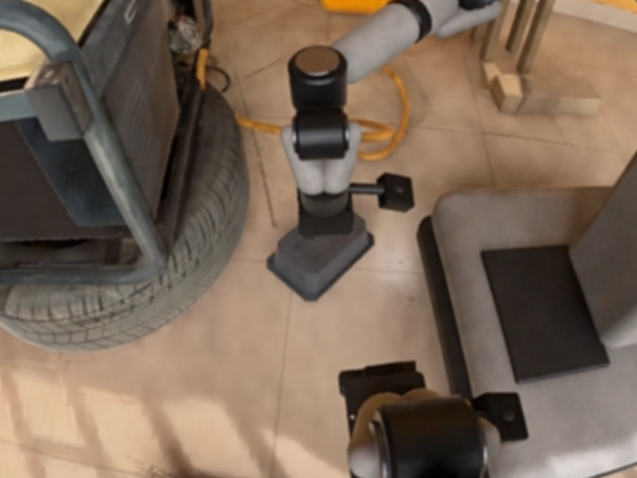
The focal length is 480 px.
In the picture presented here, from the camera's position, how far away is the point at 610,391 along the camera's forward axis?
53.9cm

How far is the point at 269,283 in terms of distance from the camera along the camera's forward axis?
86.1 cm

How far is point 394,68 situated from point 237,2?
60.5 cm

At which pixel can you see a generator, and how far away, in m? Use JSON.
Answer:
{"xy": [87, 14], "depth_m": 0.417}

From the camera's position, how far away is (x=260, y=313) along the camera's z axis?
826 millimetres

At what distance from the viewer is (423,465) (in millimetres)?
218

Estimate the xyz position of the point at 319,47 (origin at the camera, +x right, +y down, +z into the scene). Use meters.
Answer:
(0.000, -0.205, 0.493)

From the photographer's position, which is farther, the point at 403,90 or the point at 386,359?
the point at 403,90

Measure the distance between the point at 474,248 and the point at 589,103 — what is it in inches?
30.73

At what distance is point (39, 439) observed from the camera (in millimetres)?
679

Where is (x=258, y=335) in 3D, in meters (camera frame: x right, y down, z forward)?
(-0.101, 0.163, 0.804)

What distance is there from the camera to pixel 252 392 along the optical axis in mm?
747

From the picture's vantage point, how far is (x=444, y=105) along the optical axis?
115.0 cm

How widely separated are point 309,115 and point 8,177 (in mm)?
374

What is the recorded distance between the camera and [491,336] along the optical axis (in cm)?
59.3

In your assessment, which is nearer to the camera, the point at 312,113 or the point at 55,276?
the point at 312,113

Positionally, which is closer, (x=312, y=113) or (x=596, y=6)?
(x=312, y=113)

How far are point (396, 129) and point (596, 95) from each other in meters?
0.59
